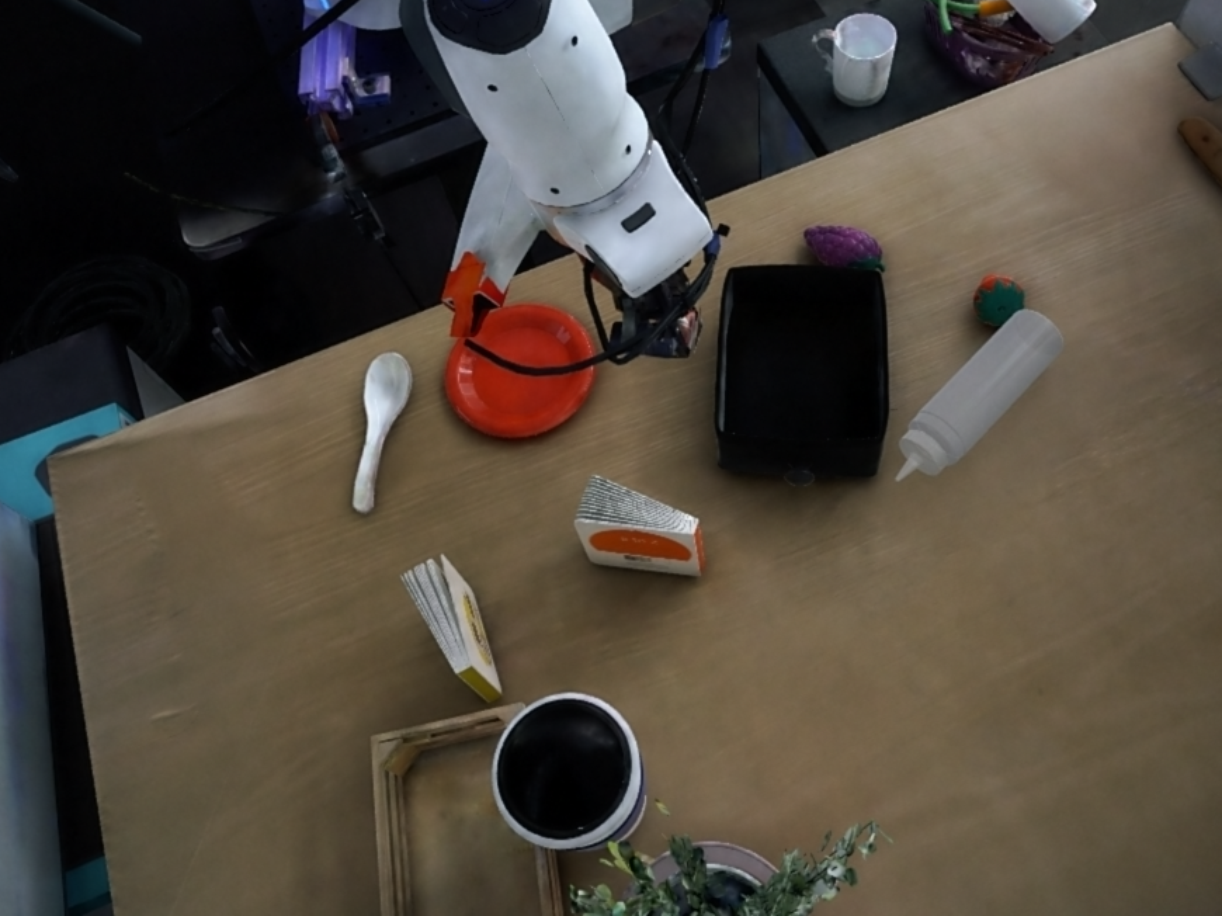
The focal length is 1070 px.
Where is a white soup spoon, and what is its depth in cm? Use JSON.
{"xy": [396, 381], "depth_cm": 95.5}
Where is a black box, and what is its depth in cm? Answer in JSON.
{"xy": [788, 337], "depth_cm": 95.2}
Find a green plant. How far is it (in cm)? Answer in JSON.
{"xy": [736, 891], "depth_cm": 67.6}
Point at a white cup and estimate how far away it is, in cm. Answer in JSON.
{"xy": [1055, 2], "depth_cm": 116.9}
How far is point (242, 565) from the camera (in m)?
0.89
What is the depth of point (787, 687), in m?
0.82
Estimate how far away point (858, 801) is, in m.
0.78
